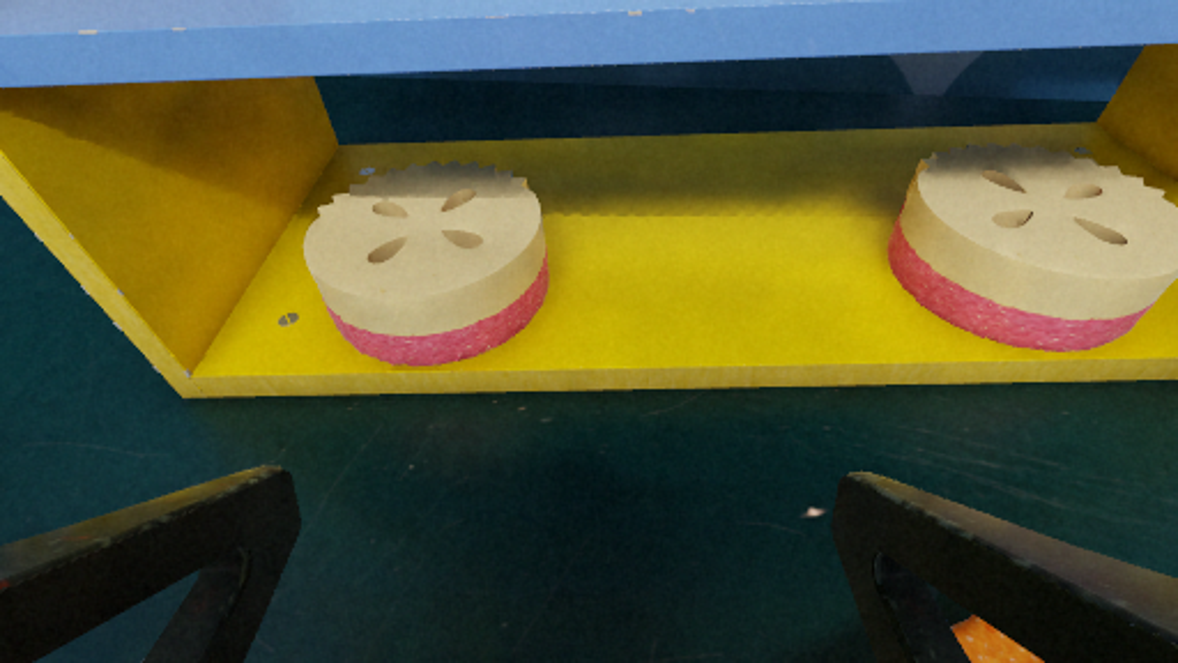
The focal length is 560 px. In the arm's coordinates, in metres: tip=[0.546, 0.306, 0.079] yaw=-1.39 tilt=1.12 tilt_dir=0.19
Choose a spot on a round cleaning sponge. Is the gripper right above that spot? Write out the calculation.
Round cleaning sponge: at (949, 240)
Going straight down, the gripper lands at: (586, 656)
Offset right in the picture: about 0.146 m
Offset up in the picture: about 0.134 m
Picture right, in the arm's axes = (cos(yaw), sin(yaw)) = (cos(-1.39), sin(-1.39)) = (0.180, -0.984)
Picture up, in the arm's axes = (-sin(yaw), cos(yaw)) = (0.984, 0.180)
Move = offset right * picture right + offset up * picture up = 0.146 * (0.180, -0.984) + 0.134 * (0.984, 0.180) = (0.158, -0.120) m
Goal = tip + move = (0.546, 0.306) + (0.158, -0.120) = (0.704, 0.186) m
Distance to move = sqrt(0.158^2 + (-0.120)^2) = 0.198 m
Lined up (within 0.02 m)? 0.198 >= 0.02, so no
